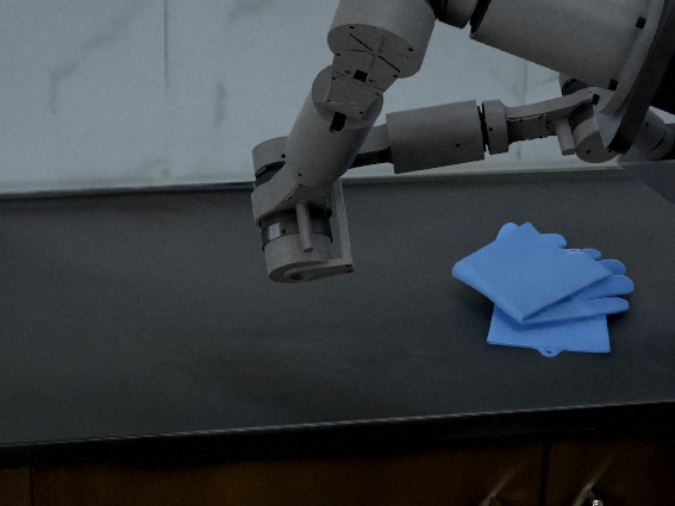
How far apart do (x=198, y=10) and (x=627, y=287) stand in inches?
24.07

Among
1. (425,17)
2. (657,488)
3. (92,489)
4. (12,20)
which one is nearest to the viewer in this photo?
(425,17)

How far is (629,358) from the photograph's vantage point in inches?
79.67

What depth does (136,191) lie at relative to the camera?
238.3cm

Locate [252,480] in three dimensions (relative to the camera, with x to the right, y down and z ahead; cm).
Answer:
(-8.4, 22.5, 190.9)

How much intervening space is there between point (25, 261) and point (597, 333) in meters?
0.650

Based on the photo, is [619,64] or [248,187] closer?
[619,64]

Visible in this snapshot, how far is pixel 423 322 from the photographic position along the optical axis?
208.6 centimetres

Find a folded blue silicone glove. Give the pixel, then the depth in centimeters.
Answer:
(556, 292), 209.6 centimeters

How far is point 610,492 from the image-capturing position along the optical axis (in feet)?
6.540

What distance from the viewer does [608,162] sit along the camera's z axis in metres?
2.484

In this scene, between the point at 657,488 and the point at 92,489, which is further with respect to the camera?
the point at 657,488

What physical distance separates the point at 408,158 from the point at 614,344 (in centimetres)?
41.0

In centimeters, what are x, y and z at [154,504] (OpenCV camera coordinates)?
(-18.0, 24.7, 190.0)

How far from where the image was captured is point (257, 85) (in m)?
2.356

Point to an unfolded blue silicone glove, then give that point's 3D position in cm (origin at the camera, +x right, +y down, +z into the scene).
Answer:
(568, 331), at (24.8, 8.4, 206.7)

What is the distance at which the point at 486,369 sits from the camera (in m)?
1.993

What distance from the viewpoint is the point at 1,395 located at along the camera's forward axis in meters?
1.913

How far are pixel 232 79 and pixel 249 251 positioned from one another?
24.0 centimetres
